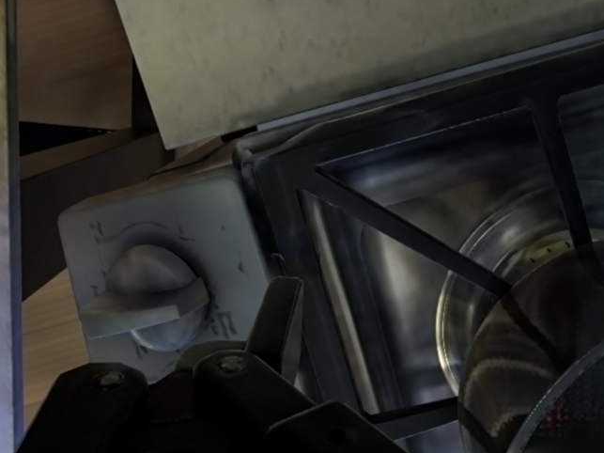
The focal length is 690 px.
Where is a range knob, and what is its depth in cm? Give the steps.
Location: (170, 287)
Opposite edges: (105, 289), (205, 306)
Size in the image = sqrt((205 - 105)**2 + (306 - 289)**2) = 101 px
Physical size ~ 5.0 cm
Depth = focal length * physical size / size in the image = 690 * 5.0 / 101 = 34.2 cm
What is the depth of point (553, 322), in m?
0.252
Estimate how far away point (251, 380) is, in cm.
10.8
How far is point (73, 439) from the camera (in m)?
0.093
